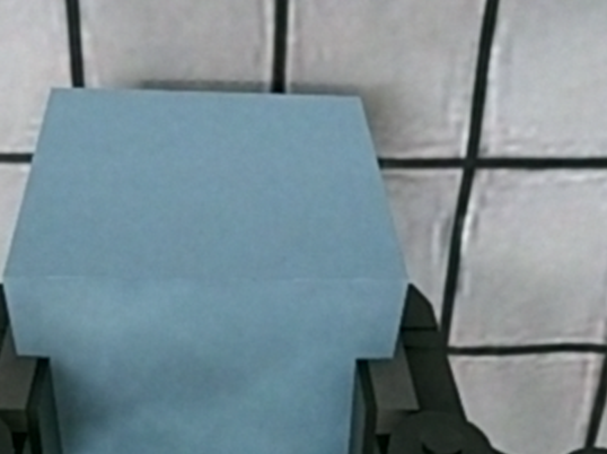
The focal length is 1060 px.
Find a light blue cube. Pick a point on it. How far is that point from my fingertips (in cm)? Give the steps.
Where the fingertips would meet: pixel (205, 317), depth ≈ 16.4 cm
Light blue cube: pixel (191, 357), depth ≈ 13.9 cm
Forward = object depth - fingertip depth = 13.9 - 16.4 = -2.5 cm
Right of the fingertips ≈ -0.1 cm
Down from the fingertips ≈ 0.2 cm
Total distance = √(forward² + right² + down²) = √((-2.5)² + (-0.1)² + 0.2²) = 2.5 cm
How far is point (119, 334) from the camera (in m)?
0.137
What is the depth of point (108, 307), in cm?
13.5
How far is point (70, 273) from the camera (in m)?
0.133
